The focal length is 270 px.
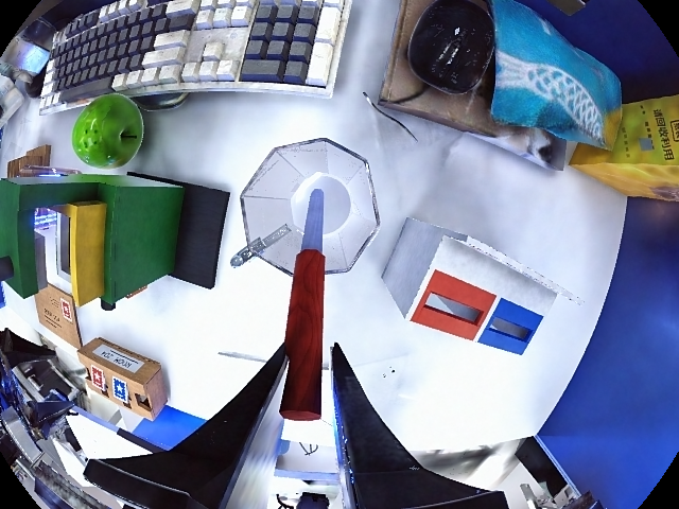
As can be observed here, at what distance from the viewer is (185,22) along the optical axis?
0.158 m

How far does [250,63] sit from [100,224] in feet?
0.564

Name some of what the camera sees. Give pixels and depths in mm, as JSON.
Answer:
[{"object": "green fruit", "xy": [98, 141], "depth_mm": 161}, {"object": "box", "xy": [484, 301], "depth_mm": 169}, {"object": "black computer mouse", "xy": [449, 41], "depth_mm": 160}, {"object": "parcel", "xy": [132, 369], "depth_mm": 250}, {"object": "green press machine", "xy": [109, 231], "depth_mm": 140}]

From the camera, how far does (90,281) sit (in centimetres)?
13.2

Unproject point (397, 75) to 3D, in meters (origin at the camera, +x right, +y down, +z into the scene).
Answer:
(0.051, -0.157, 0.197)

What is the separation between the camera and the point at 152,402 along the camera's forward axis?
25.1cm

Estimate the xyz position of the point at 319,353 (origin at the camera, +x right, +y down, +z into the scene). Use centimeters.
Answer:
(-0.7, 3.7, 9.6)

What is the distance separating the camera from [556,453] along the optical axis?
27.0 centimetres

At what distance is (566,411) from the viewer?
0.294m

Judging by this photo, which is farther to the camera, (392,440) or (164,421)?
(164,421)

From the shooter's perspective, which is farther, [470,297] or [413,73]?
[413,73]

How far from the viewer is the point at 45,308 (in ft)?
0.862

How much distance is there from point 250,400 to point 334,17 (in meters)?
0.258

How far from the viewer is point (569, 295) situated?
13.8 cm

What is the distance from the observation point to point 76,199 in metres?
0.115

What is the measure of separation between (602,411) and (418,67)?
523 millimetres

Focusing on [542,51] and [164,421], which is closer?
[542,51]

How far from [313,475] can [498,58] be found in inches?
24.07
